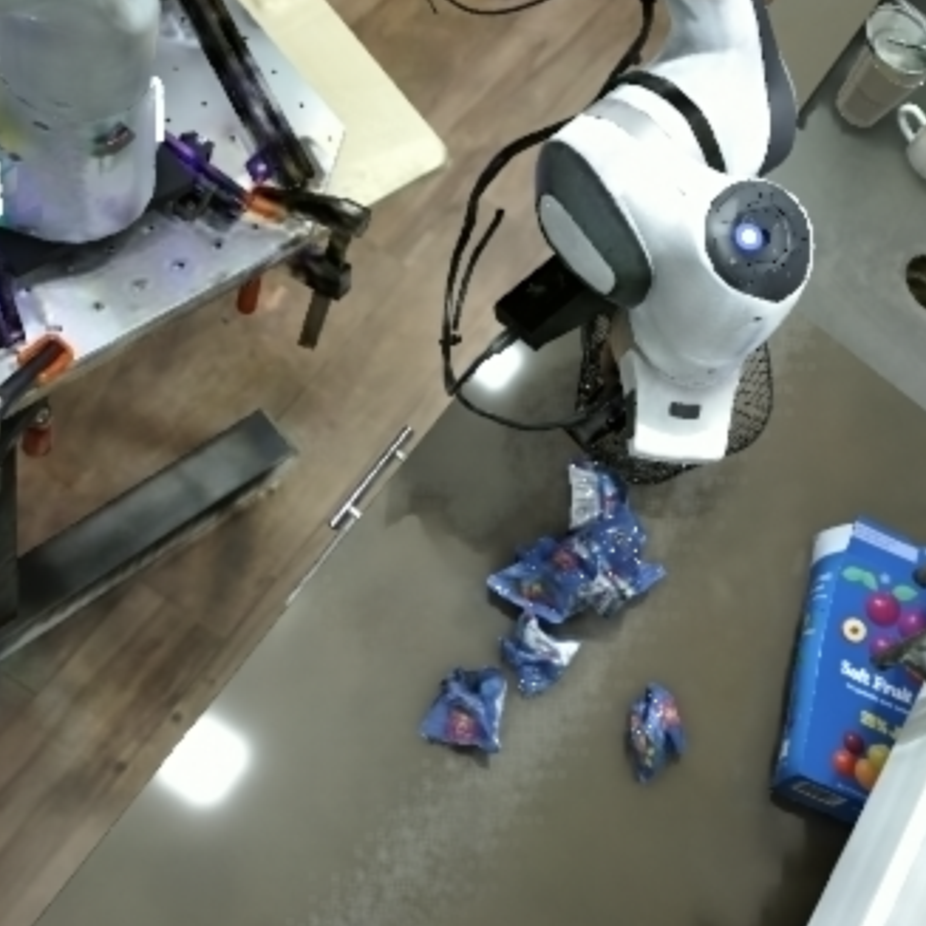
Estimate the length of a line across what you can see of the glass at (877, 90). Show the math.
Real size ~ 6.9 cm
Edge pixels: (849, 75), (897, 102)
Size in the image = sqrt((897 - 849)**2 + (102 - 75)**2) = 55 px
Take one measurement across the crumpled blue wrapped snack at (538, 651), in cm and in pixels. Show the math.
Real size ~ 5.4 cm
Edge pixels: (515, 628), (563, 676)
Size in the image = sqrt((563 - 515)**2 + (676 - 628)**2) = 68 px
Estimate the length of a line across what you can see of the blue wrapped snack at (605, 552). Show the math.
Real size ~ 6.8 cm
Edge pixels: (589, 527), (632, 594)
Size in the image = sqrt((632 - 589)**2 + (594 - 527)**2) = 80 px
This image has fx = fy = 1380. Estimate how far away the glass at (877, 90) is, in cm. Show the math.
Depth = focal length * real size / size in the image = 1380 * 6.9 / 55 = 173.1 cm
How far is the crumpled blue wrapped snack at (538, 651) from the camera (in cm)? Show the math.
Depth = focal length * real size / size in the image = 1380 * 5.4 / 68 = 109.6 cm
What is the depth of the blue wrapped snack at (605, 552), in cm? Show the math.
Depth = focal length * real size / size in the image = 1380 * 6.8 / 80 = 117.3 cm
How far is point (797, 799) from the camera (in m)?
1.149
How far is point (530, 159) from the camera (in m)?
2.490
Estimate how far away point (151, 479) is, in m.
1.928
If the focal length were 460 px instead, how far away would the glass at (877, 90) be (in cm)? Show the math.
Depth = focal length * real size / size in the image = 460 * 6.9 / 55 = 57.7 cm
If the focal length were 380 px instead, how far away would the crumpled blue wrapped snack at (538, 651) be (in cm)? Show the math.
Depth = focal length * real size / size in the image = 380 * 5.4 / 68 = 30.2 cm
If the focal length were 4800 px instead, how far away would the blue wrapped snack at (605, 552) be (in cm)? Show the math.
Depth = focal length * real size / size in the image = 4800 * 6.8 / 80 = 408.0 cm
